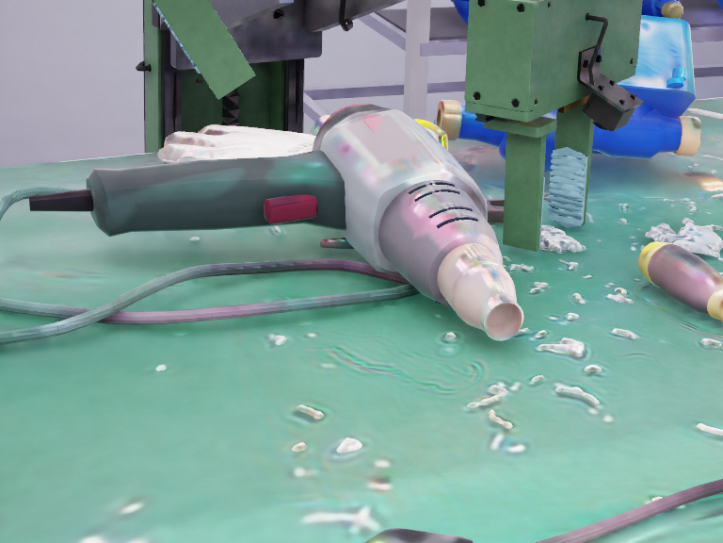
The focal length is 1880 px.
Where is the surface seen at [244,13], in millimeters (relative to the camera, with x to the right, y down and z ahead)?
(-92, -203, 1478)

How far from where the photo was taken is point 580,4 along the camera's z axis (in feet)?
3.68

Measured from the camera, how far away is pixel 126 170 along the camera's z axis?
1.14 m

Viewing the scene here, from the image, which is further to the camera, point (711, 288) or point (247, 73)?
point (711, 288)

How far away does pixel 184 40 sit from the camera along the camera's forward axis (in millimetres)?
982

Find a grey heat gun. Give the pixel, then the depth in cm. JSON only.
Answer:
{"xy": [379, 188], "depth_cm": 108.8}

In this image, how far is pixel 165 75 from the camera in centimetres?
163.8

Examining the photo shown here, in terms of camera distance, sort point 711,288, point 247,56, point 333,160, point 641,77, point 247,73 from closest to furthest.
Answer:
point 247,73
point 711,288
point 333,160
point 641,77
point 247,56

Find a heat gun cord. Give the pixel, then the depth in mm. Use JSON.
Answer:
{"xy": [73, 321], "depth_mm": 1013}

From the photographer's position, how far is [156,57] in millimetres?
1643

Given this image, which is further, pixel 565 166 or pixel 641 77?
pixel 641 77

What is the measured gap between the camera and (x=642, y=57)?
4.256 feet

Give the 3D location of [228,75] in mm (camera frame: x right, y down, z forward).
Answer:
(-71, -104, 997)

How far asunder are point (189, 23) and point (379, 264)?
0.21 metres

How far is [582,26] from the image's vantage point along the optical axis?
1.13 metres

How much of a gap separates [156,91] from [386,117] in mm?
538

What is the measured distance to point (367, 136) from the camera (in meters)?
1.14

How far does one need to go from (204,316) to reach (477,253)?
0.507ft

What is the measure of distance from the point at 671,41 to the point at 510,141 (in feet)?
0.71
